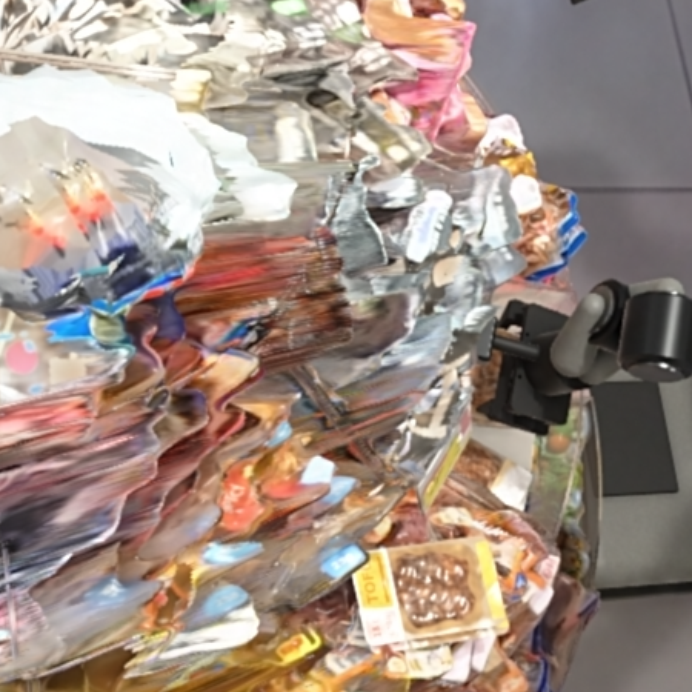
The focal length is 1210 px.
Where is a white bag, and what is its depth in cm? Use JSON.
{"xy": [43, 199], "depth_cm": 66.4}
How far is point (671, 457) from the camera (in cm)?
200.0
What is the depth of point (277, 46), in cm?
79.8
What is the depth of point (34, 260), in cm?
66.0
